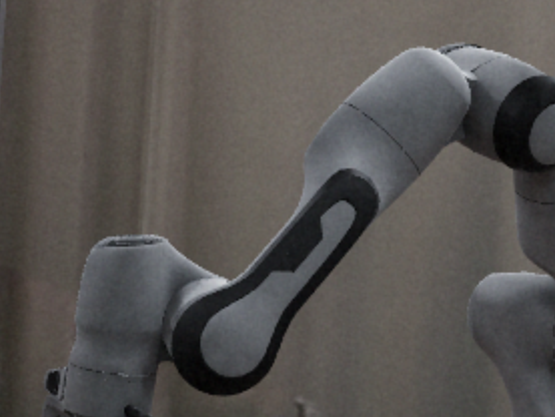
<question>Q: distance between pixel (297, 271) and pixel (407, 119) in feet?</question>
<answer>0.6 feet</answer>
<question>Q: distance between pixel (547, 197) and pixel (547, 131) in feet?</question>
<answer>0.5 feet</answer>
<question>Q: distance between pixel (347, 149) and pixel (99, 371) in feet?</question>
<answer>1.1 feet</answer>
<question>What's the range from the camera to pixel (547, 131) in feet?</question>
<answer>4.5 feet</answer>
<question>Please tell me the depth of pixel (347, 149) as seen from the camera. Use feet.</question>
<answer>4.4 feet</answer>
